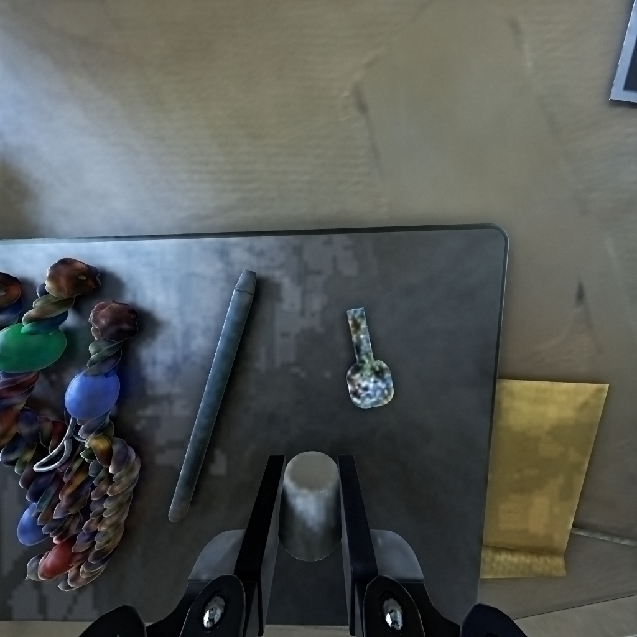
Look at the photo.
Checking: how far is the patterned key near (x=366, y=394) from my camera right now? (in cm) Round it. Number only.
10
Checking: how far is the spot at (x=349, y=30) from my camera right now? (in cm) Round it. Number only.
10
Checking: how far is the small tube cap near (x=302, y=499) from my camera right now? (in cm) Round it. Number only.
6
